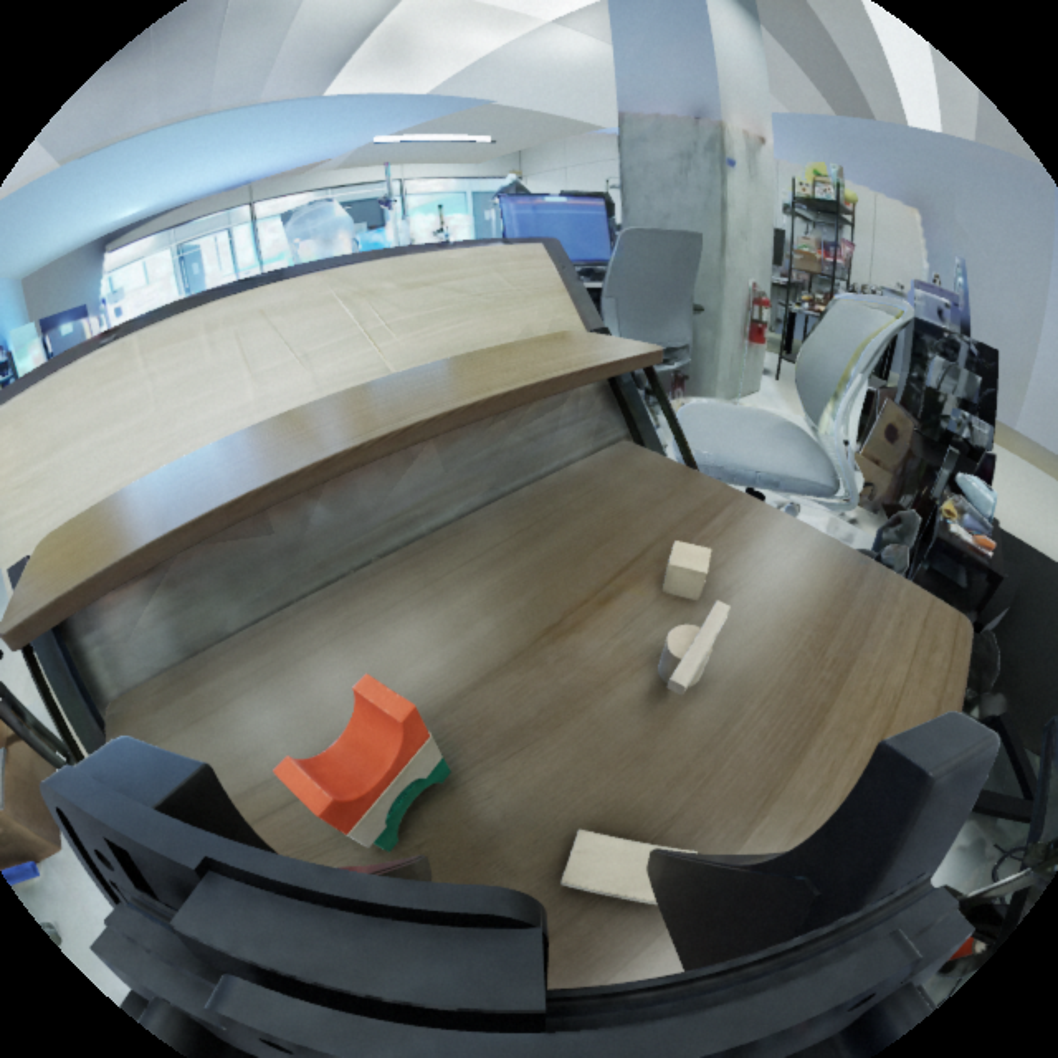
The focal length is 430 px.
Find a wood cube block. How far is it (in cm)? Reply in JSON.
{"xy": [696, 562], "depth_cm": 29.8}
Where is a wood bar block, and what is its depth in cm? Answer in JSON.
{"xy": [714, 620], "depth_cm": 24.0}
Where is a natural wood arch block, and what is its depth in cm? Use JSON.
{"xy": [420, 767], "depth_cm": 17.5}
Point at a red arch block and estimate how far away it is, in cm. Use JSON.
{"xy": [376, 726], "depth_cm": 16.0}
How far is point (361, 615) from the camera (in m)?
0.314
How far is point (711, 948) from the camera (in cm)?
6.2
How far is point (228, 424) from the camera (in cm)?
31.5
